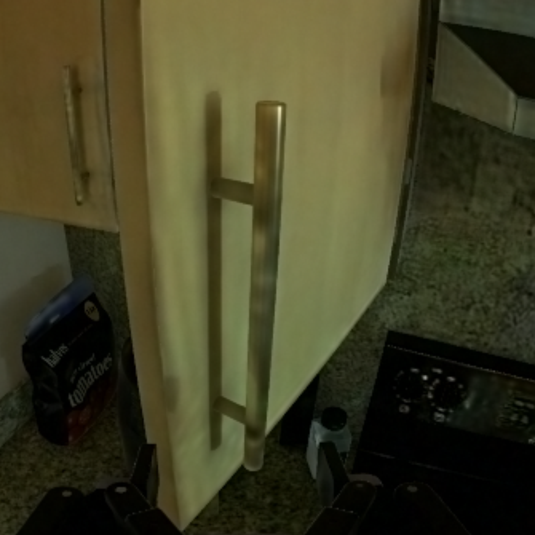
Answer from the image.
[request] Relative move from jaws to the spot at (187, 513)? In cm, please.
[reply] Left 3.0 cm / down 7.9 cm / forward 6.5 cm.
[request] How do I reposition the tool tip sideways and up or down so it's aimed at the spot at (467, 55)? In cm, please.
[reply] Right 21.5 cm / up 26.5 cm.
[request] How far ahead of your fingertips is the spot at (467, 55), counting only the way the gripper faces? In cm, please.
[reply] ~19.3 cm.
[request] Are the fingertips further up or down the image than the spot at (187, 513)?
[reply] Up.
